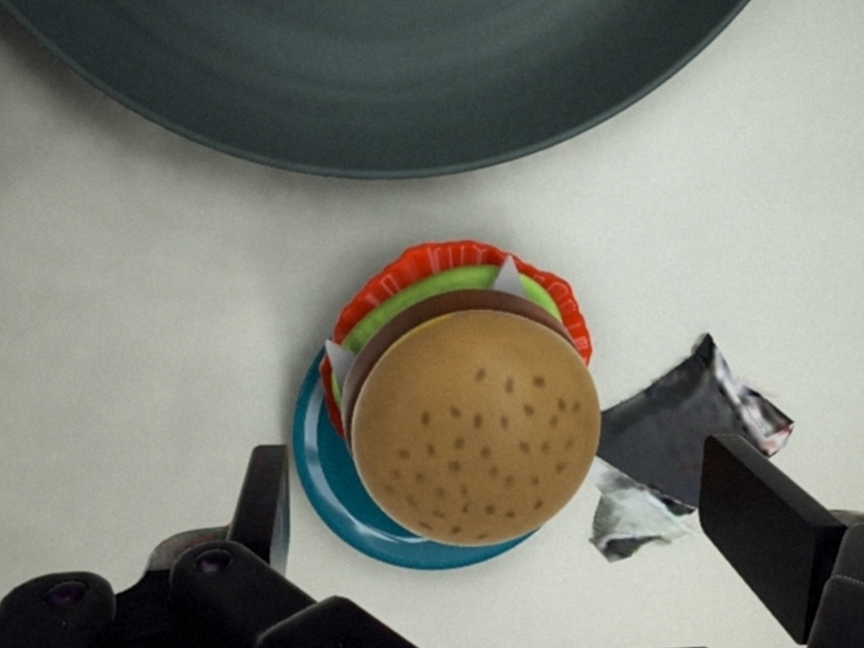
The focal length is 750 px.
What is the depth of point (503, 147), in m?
0.20
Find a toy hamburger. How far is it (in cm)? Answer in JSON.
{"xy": [442, 371], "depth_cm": 17.4}
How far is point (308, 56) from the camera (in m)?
0.22
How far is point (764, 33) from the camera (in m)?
0.24
